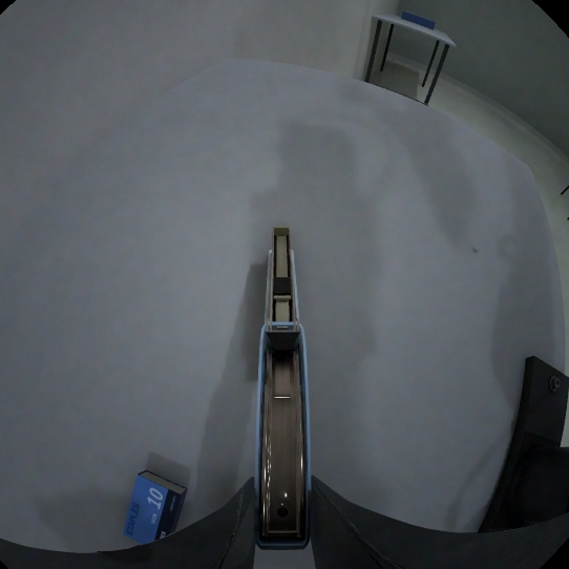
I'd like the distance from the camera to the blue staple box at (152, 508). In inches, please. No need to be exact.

Roughly 4 inches.

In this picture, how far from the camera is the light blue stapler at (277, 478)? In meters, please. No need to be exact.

Roughly 0.07 meters from the viewpoint.

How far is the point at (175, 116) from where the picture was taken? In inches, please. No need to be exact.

Its depth is about 11 inches.

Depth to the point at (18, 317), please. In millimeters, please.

It's 153 millimeters away.

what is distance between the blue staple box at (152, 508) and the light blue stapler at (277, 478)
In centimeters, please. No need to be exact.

About 10 centimeters apart.

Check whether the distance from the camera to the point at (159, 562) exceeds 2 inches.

no

